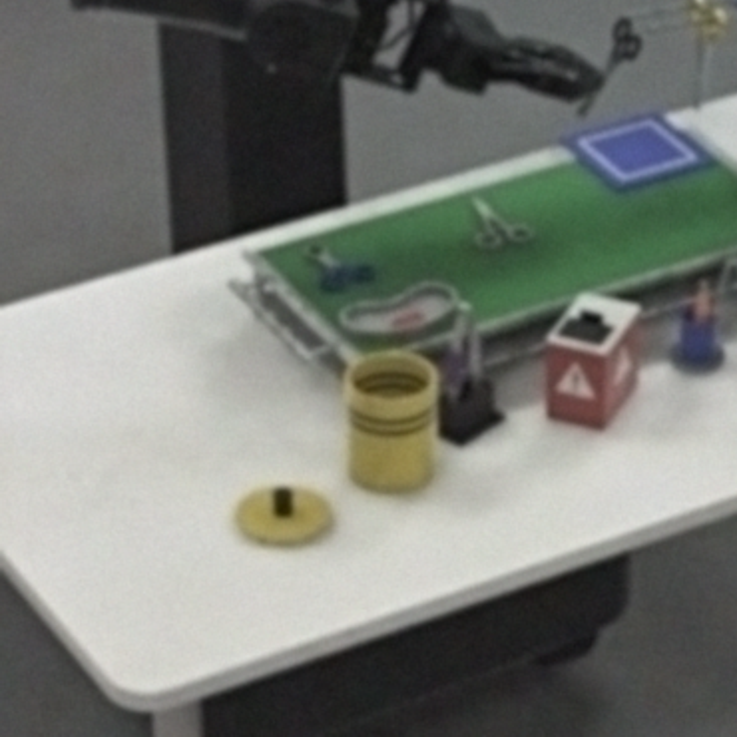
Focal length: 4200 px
- teleop here, will the tub fit between the pads at 0.04 m open?
- No
- What's the z-distance of the cover from the camera?
- Somewhere near 3.8 m.
- Is it the cover or the tub that's larger?
- I'd go with the tub.
- Give me the direct distance from the tub @ (401, 445) to the dish @ (367, 327).
- It comes to 0.2 m.
